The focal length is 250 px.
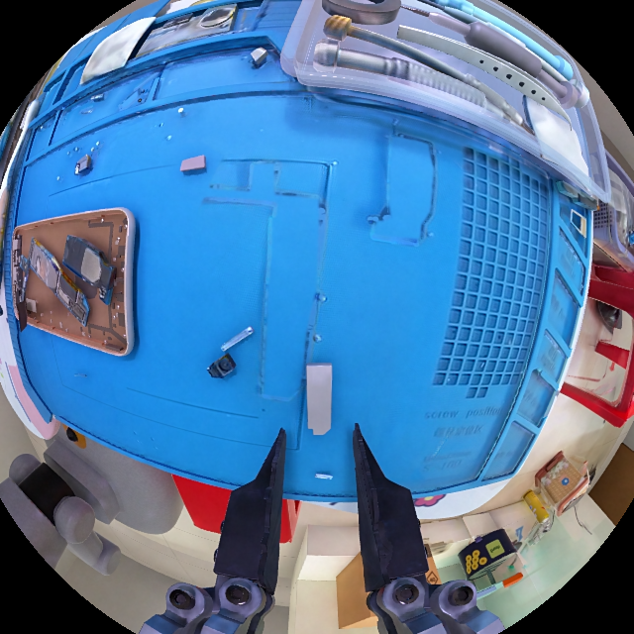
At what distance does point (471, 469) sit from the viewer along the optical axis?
0.129 m

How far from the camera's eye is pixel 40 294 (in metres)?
0.098

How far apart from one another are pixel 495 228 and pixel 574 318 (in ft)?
0.316

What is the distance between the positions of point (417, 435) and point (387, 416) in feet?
0.081

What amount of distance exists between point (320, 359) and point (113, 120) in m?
0.176

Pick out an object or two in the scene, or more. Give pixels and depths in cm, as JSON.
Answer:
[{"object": "brown phone housing", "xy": [108, 236], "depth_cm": 9.2}, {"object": "black speaker module", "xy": [89, 268], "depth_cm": 9.0}, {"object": "clear plastic container", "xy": [299, 46], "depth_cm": 5.4}]

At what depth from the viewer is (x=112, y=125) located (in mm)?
79

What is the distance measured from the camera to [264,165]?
90 mm

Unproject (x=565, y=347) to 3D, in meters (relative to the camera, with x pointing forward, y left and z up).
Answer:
(0.105, -0.161, -0.020)

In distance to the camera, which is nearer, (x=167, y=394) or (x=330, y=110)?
(x=330, y=110)

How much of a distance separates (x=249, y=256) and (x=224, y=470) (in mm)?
124

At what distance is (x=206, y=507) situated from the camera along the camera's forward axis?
36.3cm

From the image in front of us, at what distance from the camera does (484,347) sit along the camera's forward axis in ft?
0.355

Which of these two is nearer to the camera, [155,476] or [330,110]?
[330,110]

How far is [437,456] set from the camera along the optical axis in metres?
0.124

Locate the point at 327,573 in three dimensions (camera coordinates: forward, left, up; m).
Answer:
(0.629, -0.041, -1.020)

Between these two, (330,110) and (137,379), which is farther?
(137,379)

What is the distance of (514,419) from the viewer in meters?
0.116
